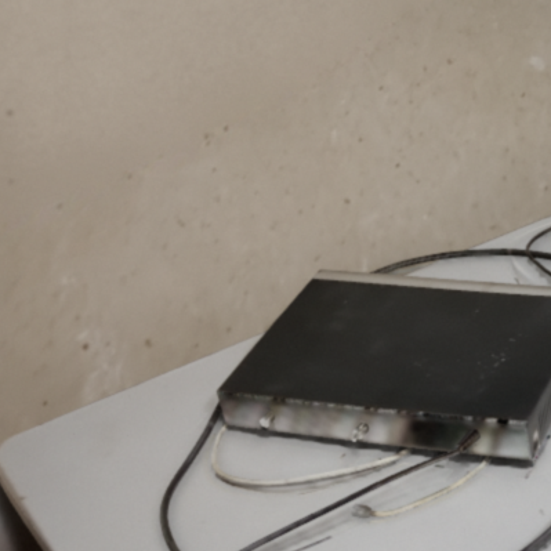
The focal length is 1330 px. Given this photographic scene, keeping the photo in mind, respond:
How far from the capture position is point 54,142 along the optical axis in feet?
3.782

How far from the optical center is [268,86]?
1.223m

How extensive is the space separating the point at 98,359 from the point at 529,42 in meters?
0.531

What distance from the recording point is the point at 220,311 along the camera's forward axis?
4.202 ft

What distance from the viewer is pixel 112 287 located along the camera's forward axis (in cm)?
122.1

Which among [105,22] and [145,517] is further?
[105,22]

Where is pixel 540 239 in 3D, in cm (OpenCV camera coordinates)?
(26.3, -3.6, 131.9)

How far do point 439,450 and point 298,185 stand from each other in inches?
13.55

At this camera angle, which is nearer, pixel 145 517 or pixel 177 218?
pixel 145 517

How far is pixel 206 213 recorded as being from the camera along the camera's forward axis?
123.8cm

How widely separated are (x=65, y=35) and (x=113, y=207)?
0.159 m

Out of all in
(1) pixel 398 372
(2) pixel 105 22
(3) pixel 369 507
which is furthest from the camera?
(2) pixel 105 22

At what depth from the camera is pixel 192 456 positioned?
1076mm

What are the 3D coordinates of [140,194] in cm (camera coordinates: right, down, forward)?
(-12.2, -7.3, 120.2)

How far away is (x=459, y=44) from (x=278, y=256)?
27.0 centimetres

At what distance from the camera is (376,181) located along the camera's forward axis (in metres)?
1.311

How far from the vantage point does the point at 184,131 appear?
1201 mm
